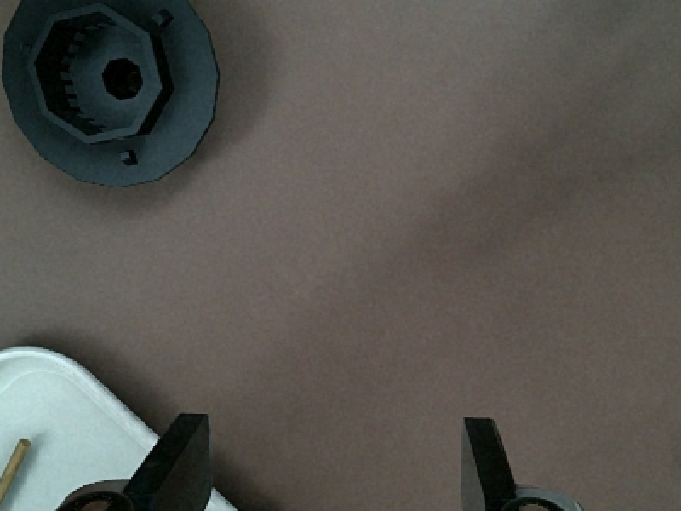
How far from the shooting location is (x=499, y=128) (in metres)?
0.265

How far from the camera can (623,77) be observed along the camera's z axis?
0.843 ft

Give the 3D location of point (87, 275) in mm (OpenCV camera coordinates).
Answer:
(-109, 9, 294)

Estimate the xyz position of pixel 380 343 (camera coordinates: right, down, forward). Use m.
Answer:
(0.018, 0.038, 0.288)

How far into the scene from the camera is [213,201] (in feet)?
0.926

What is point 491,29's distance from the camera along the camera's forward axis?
258mm

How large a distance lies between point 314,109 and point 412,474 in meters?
0.165

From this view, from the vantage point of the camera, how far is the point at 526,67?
0.852ft

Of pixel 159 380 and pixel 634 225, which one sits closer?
pixel 634 225

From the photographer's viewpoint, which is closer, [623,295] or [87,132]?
[87,132]

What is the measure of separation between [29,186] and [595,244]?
0.238 m

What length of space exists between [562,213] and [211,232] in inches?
5.75

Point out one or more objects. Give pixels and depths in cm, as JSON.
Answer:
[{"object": "black round insert", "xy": [74, 96], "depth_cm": 26.0}]

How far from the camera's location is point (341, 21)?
0.864 feet

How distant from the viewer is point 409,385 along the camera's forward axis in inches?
11.42

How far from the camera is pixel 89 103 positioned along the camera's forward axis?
0.261 meters

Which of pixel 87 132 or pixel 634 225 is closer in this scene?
pixel 87 132

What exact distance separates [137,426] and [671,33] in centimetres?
26.8
